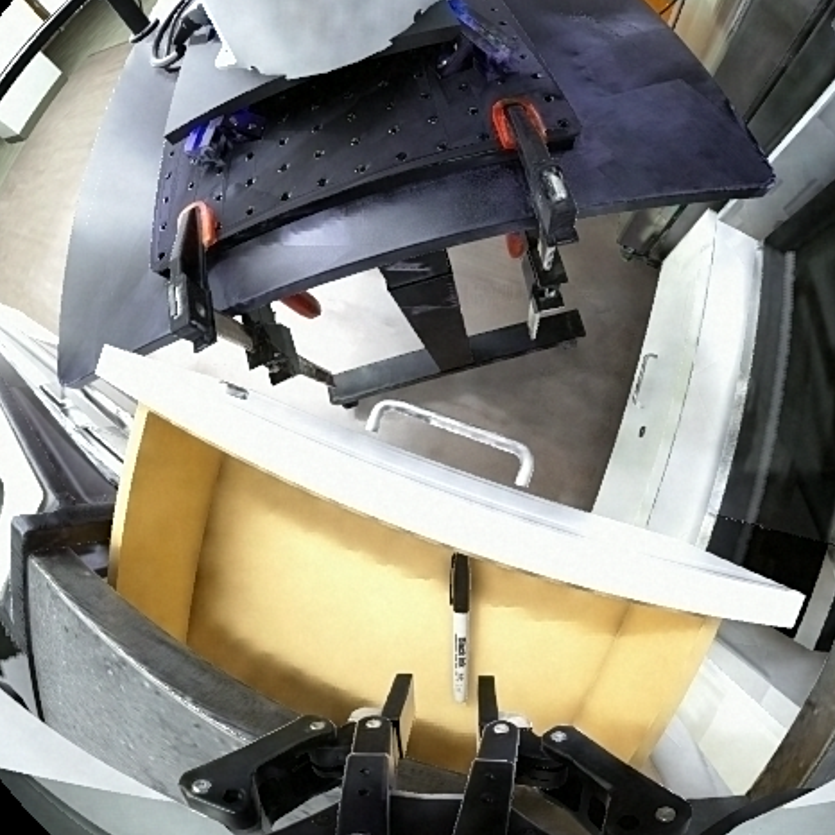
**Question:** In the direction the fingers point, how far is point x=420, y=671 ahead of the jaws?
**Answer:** Ignoring sideways offset, point x=420, y=671 is ahead of the fingertips along the gripper's pointing direction by 14.9 cm.

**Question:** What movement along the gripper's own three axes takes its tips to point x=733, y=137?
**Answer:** The fingertips will meet point x=733, y=137 after a gripper-frame move of 20.6 cm to the right, 32.8 cm up and 3.9 cm forward.

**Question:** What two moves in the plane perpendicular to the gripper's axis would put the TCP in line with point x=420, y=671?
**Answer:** In the gripper's frame, pointing the fingers straight at point x=420, y=671 calls for a shift of 3.2 cm to the left and 7.7 cm down.

